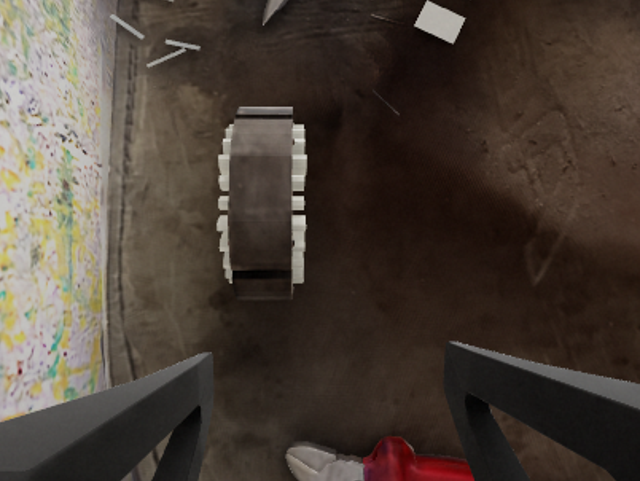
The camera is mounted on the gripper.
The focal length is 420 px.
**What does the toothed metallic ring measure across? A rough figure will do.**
A gripper closing on the toothed metallic ring needs an opening of about 4 centimetres.

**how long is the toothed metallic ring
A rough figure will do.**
The real-world length of the toothed metallic ring comes to approximately 9 centimetres.

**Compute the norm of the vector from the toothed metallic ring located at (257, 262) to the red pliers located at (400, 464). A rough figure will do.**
The distance of the toothed metallic ring located at (257, 262) from the red pliers located at (400, 464) is about 15 centimetres.

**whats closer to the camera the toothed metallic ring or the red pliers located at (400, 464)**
In the comparison between the toothed metallic ring and the red pliers located at (400, 464), the closer to the camera is the toothed metallic ring.

